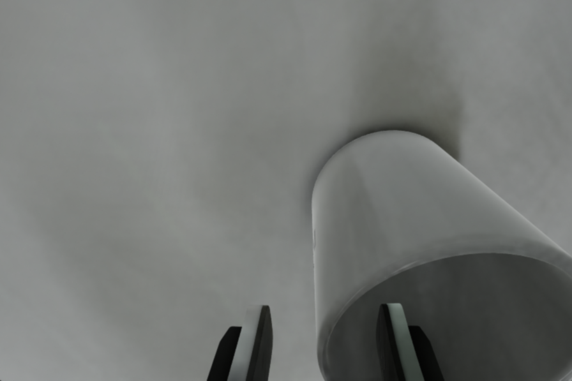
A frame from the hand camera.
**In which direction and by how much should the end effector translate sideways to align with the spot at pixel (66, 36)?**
left: 11.8 centimeters

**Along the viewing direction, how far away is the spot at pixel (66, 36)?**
12.9 centimeters

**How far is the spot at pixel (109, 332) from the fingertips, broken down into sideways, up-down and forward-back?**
left: 16.5 centimeters; down: 11.4 centimeters; forward: 7.5 centimeters

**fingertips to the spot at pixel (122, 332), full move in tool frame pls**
left: 15.5 centimeters; down: 11.4 centimeters; forward: 7.5 centimeters

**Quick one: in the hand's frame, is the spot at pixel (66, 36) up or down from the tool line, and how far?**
up: 9.2 centimeters

